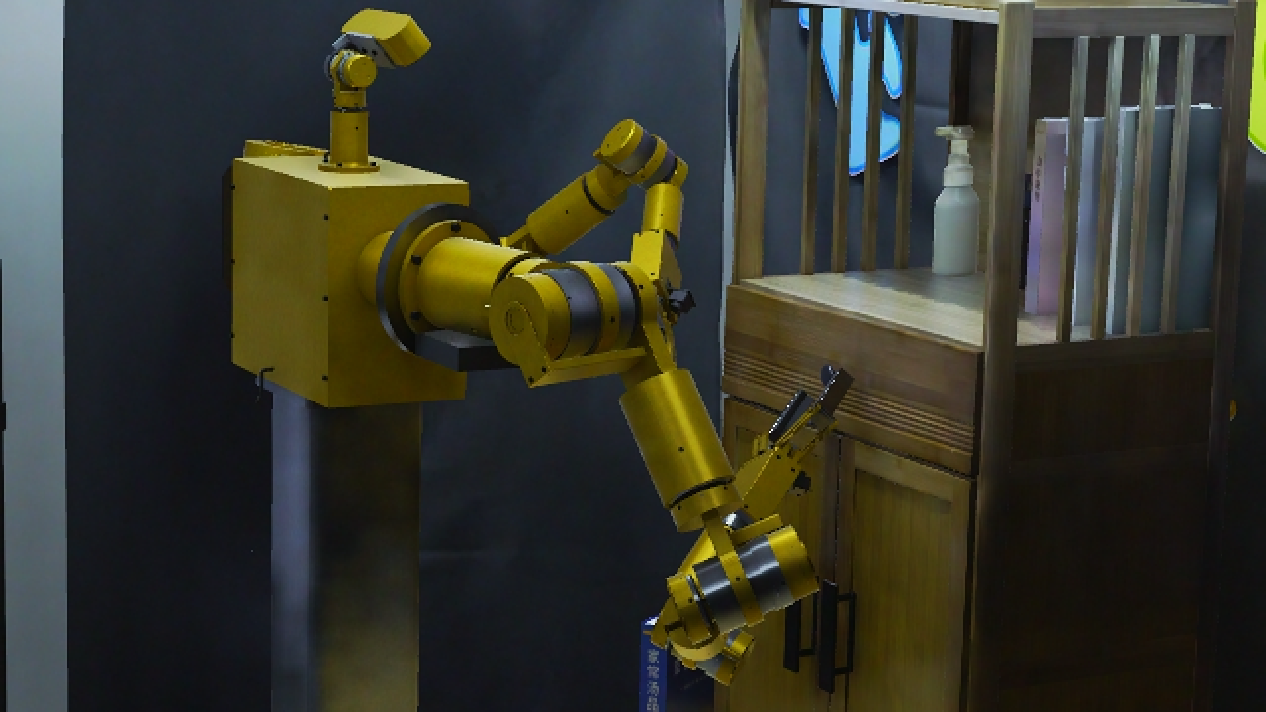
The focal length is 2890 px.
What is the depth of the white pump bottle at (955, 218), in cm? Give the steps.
Real size ≈ 11.7 cm
Opposite edges: (954, 276), (957, 186)
Size in pixels = √((957 - 954)² + (276 - 186)²) = 90 px
Distance from the camera = focal length × real size / size in pixels = 2890 × 11.7 / 90 = 375.7 cm
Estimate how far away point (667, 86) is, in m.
4.283
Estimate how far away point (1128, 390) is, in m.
3.312
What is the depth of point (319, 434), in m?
3.337
